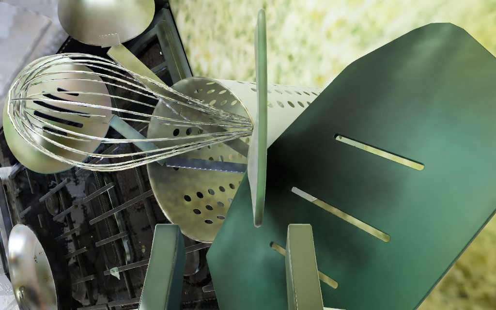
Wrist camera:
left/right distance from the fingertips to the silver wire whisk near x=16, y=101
Left 14.9 centimeters
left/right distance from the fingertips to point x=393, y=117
Right 7.4 centimeters
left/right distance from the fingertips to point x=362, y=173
Right 5.9 centimeters
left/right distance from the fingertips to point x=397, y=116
Right 7.6 centimeters
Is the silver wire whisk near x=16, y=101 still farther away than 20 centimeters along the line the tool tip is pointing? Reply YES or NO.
NO
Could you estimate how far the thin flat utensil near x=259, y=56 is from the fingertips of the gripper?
~6.2 centimeters
